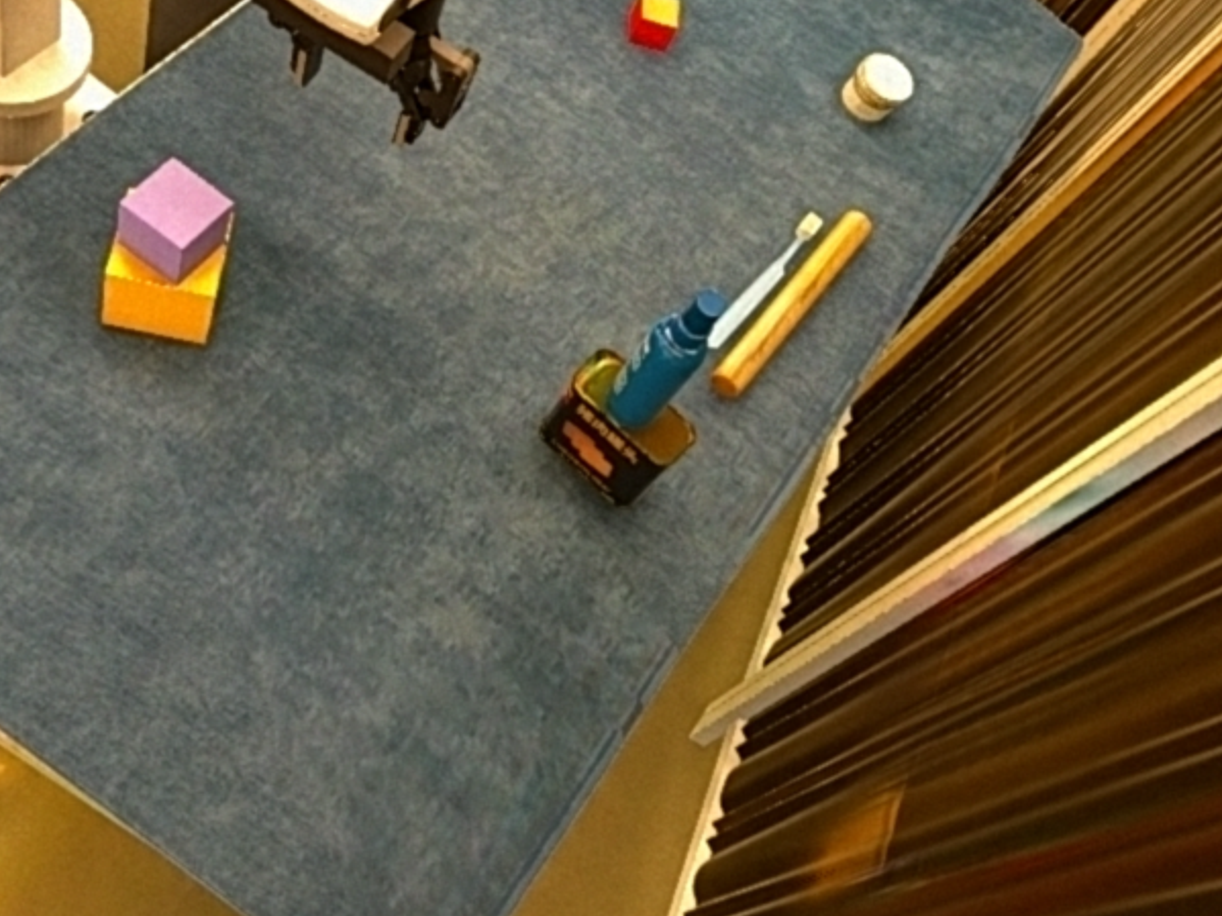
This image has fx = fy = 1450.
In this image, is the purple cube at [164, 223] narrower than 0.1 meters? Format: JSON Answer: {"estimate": true}
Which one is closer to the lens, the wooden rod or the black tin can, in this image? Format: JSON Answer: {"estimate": "black tin can"}
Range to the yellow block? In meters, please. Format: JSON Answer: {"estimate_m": 0.986}
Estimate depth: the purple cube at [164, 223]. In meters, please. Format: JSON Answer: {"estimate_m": 0.928}
